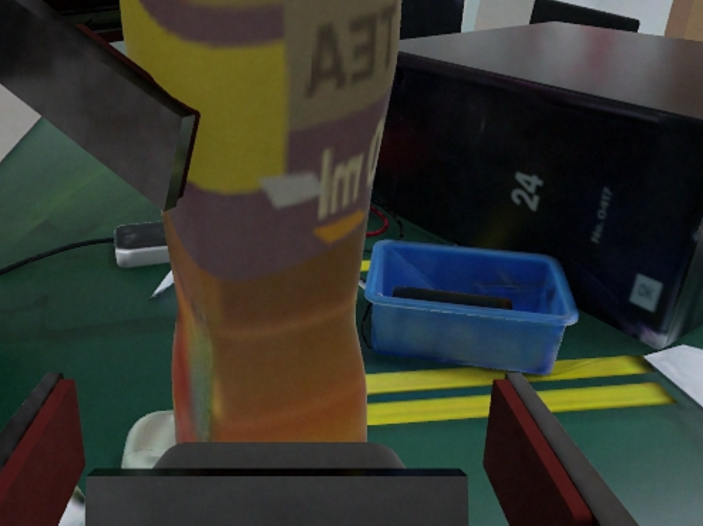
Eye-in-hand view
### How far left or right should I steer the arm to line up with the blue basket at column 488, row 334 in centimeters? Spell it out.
Right: fifteen centimetres.

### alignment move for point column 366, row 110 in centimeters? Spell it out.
Right: two centimetres / up: seven centimetres.

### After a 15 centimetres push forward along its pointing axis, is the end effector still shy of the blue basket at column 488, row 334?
Yep.

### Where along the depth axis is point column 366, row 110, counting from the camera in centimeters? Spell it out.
Fourteen centimetres.

